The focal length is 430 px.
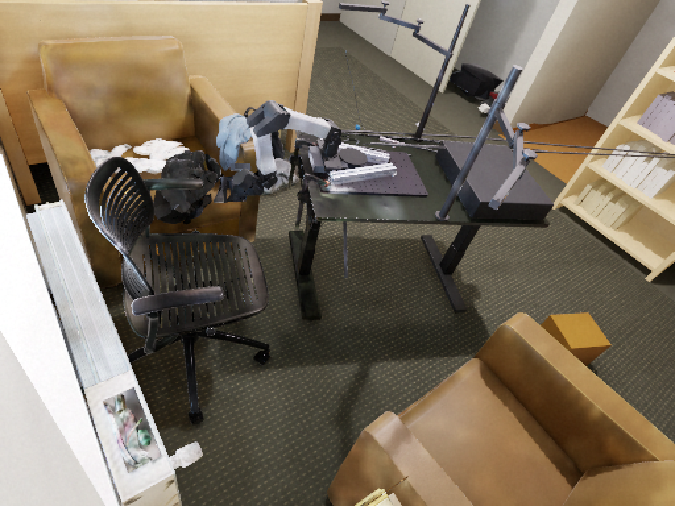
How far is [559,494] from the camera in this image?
1.387 m

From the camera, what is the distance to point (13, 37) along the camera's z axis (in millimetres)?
1772

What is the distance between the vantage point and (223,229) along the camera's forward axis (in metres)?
2.110

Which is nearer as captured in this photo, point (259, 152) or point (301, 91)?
point (259, 152)

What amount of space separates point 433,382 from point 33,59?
7.498ft

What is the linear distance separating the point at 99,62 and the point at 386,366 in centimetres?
186.1

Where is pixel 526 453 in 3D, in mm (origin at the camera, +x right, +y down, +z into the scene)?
(629, 668, 1436)

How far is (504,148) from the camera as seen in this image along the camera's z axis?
204.6 centimetres

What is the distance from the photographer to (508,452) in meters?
1.415

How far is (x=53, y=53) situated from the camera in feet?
5.781

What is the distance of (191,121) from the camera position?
221.4 cm

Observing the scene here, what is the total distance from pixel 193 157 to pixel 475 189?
47.34 inches

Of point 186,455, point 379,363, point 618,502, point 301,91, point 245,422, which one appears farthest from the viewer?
point 301,91

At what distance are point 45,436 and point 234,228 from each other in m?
1.820

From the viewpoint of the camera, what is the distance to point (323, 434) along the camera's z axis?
176.3 centimetres

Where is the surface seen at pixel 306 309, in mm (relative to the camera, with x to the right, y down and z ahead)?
(-149, 269, 2074)
